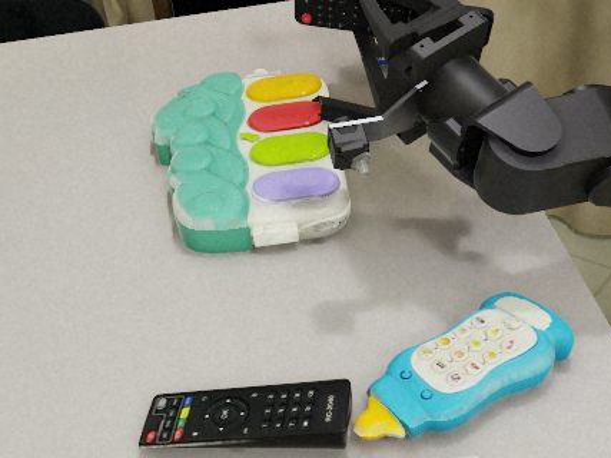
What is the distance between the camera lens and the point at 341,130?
684mm

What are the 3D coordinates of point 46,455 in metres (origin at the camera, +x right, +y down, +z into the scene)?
(-0.178, 0.156, 0.669)

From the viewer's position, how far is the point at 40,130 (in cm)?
104.6

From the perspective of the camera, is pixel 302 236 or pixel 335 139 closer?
pixel 335 139

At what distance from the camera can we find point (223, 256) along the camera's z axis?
833 mm

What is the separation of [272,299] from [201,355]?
79 mm

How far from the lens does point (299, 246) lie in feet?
2.735

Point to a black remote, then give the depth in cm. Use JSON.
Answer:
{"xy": [173, 415], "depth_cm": 67.2}

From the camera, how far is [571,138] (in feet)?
2.174

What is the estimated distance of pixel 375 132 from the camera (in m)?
0.700

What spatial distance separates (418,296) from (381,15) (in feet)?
0.716

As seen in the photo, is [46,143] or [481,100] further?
[46,143]

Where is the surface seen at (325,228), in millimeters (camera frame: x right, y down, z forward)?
(17, -1, 830)

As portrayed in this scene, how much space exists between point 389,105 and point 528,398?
237 mm

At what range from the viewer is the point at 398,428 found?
0.637m

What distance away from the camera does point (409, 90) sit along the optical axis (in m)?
0.699

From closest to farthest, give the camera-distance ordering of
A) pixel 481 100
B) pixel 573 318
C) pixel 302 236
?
pixel 481 100
pixel 573 318
pixel 302 236

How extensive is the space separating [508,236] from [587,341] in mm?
136

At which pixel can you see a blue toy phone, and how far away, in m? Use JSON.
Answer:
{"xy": [435, 390], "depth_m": 0.646}

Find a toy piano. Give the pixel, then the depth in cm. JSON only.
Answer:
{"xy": [219, 175], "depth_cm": 87.6}
